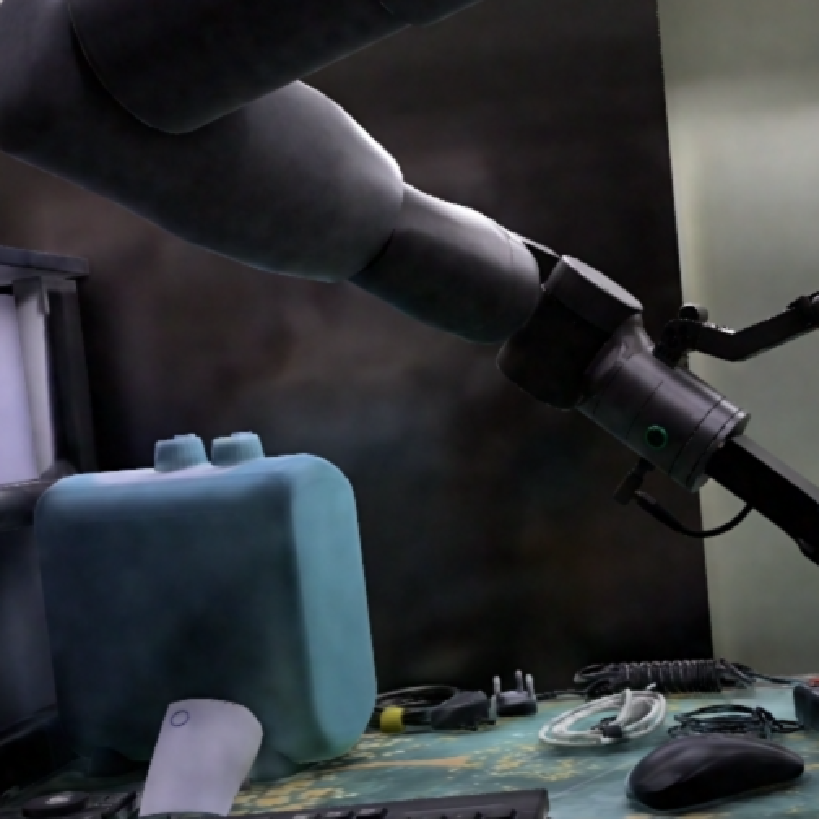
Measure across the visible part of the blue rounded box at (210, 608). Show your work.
Real span ≈ 24.1 cm
Endpoints: (47, 628), (365, 591)
Span in the image = √((365 - 47)² + (628 - 591)²) = 320 px
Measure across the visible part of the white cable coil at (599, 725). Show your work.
Real span ≈ 9.3 cm
Endpoints: (546, 744), (666, 702)
Span in the image = √((666 - 546)² + (744 - 702)²) = 127 px
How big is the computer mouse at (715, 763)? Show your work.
Real span ≈ 10.3 cm
Endpoints: (624, 787), (786, 746)
Span in the image = √((786 - 624)² + (787 - 746)²) = 167 px
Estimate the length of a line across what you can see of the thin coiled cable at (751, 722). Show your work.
Real span ≈ 8.6 cm
Endpoints: (676, 721), (804, 723)
Span in the image = √((804 - 676)² + (723 - 721)²) = 128 px
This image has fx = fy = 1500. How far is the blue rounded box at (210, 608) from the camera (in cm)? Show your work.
Distance from the camera = focal length × real span / span in the image = 1500 × 24.1 / 320 = 113.0 cm
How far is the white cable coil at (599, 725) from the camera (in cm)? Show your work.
Distance from the camera = focal length × real span / span in the image = 1500 × 9.3 / 127 = 109.8 cm
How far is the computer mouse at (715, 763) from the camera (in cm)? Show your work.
Distance from the camera = focal length × real span / span in the image = 1500 × 10.3 / 167 = 92.5 cm
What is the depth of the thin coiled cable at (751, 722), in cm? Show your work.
Distance from the camera = focal length × real span / span in the image = 1500 × 8.6 / 128 = 100.8 cm
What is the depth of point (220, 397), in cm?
123.8
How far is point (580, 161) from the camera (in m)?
1.171
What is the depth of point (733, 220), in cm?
116.6
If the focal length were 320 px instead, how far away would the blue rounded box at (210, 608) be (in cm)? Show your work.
Distance from the camera = focal length × real span / span in the image = 320 × 24.1 / 320 = 24.1 cm
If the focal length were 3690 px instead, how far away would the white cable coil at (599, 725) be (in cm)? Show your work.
Distance from the camera = focal length × real span / span in the image = 3690 × 9.3 / 127 = 270.2 cm
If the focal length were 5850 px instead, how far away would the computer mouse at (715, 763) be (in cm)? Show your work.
Distance from the camera = focal length × real span / span in the image = 5850 × 10.3 / 167 = 360.8 cm
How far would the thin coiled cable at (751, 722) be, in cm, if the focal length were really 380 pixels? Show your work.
Distance from the camera = focal length × real span / span in the image = 380 × 8.6 / 128 = 25.5 cm
